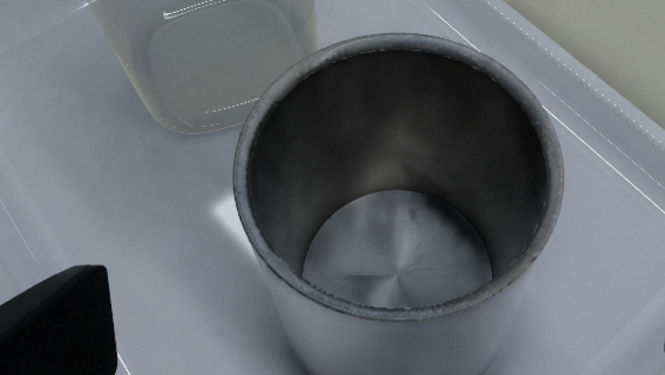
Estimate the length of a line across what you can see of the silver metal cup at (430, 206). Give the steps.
True size ~ 6.6 cm
Edges: (263, 275), (561, 153)
Size in the image = sqrt((561 - 263)**2 + (275 - 153)**2) = 322 px
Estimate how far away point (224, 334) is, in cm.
20.3
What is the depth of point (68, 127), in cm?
24.3
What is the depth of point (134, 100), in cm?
25.1
